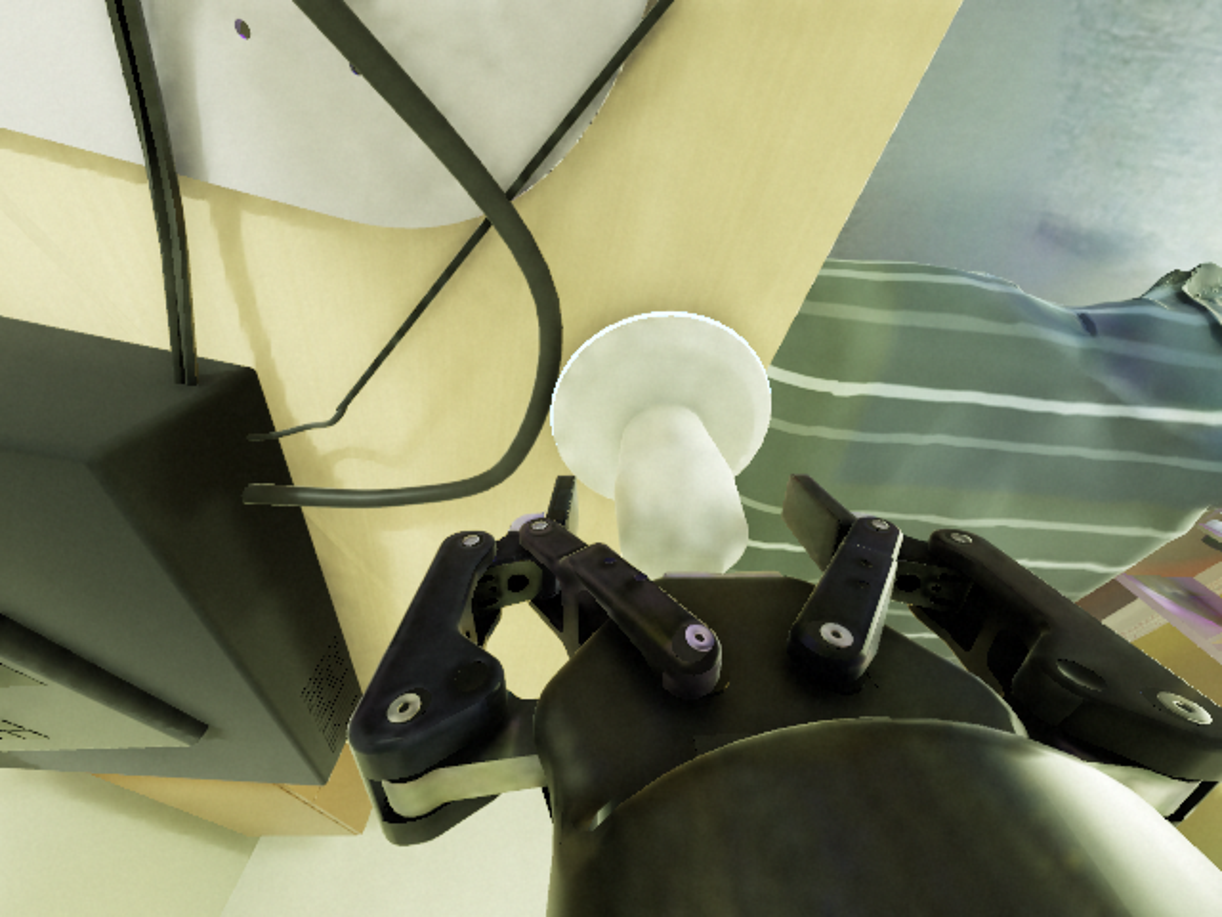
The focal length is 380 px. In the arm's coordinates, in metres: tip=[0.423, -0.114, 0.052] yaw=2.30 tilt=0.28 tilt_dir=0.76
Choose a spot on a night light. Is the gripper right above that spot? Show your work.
Night light: pixel (686, 375)
Going straight down, the gripper lands at: (656, 396)
Gap right in the image ≈ 0.009 m
Gap up in the image ≈ 0.030 m
Image right, in the arm's axes = (cos(yaw), sin(yaw)) = (cos(2.30), sin(2.30)) = (-0.666, 0.746)
Image up, in the arm's axes = (-sin(yaw), cos(yaw)) = (-0.746, -0.666)
Move = gap right × image right + gap up × image up = 0.009 × (-0.666, 0.746) + 0.030 × (-0.746, -0.666) = (-0.028, -0.013) m
Goal = tip + move = (0.423, -0.114) + (-0.028, -0.013) = (0.395, -0.127) m
Distance to move = √((-0.028)² + (-0.013)²) = 0.031 m
Lined up (within 0.02 m)? 0.031 ≥ 0.02, so no
